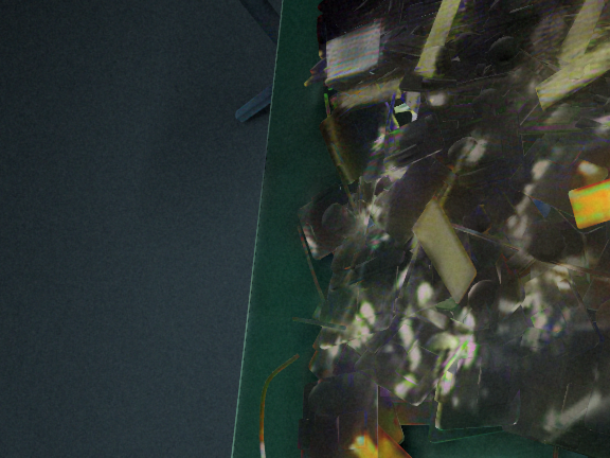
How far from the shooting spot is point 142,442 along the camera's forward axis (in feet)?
4.905

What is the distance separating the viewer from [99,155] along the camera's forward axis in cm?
209.4

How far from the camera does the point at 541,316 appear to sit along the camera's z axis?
0.286m

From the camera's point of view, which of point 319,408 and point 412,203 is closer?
point 319,408

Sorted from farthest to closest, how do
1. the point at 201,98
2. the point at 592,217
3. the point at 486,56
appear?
the point at 201,98, the point at 486,56, the point at 592,217

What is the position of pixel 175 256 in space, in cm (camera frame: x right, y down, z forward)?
(-27.9, 5.8, 172.2)

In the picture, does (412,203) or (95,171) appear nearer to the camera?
(412,203)

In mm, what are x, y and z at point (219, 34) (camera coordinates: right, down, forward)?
(-223, -508, 2088)

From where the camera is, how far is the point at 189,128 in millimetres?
1940

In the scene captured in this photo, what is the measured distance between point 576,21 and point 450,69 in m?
0.062

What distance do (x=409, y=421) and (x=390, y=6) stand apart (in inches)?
9.34

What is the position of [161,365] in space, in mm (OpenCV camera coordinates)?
(-282, 268, 1573)

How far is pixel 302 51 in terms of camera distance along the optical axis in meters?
0.505

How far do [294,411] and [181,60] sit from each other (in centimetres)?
186.0

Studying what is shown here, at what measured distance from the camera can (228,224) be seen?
1.684 metres

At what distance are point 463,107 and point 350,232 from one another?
7.8 centimetres

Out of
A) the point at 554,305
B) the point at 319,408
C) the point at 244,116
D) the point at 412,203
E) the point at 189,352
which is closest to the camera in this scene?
the point at 554,305

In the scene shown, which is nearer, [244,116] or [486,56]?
[486,56]

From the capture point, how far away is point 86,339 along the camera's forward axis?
68.30 inches

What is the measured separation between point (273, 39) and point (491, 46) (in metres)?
1.277

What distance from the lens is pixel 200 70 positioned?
6.715 feet

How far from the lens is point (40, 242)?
2027 mm

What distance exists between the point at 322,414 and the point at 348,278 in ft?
0.202
